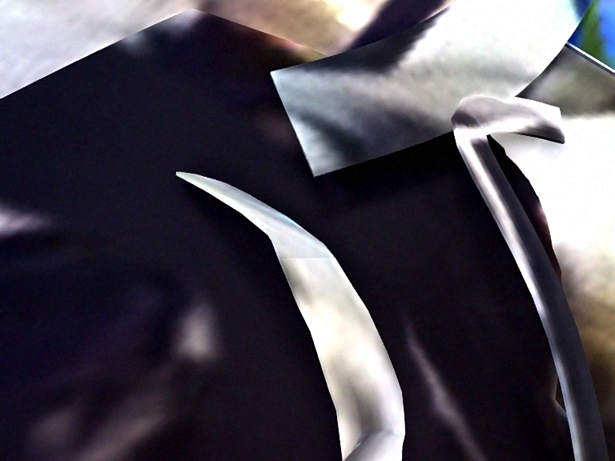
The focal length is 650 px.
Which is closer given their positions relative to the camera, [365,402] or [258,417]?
[365,402]

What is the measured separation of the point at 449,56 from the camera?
0.147 metres

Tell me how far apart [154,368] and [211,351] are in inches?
0.47

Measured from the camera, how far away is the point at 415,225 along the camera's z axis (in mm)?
145

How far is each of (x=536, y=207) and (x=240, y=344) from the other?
7.6 cm

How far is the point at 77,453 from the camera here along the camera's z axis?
131 millimetres

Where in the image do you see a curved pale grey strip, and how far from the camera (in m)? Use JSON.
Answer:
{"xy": [363, 364], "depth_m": 0.092}

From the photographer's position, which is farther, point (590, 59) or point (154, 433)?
point (590, 59)

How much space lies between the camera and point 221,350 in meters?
0.130

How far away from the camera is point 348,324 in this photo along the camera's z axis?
3.73 inches

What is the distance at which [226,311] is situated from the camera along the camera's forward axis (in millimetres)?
132

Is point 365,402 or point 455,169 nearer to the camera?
point 365,402

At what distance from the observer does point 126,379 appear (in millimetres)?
130

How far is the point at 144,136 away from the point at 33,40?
3.8cm

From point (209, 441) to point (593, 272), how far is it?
0.095m

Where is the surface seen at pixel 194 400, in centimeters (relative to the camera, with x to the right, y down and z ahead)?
(-2.2, 3.4, 12.9)

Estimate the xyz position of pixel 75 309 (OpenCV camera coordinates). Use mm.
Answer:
(-49, 17, 138)

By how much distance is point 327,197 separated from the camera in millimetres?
144
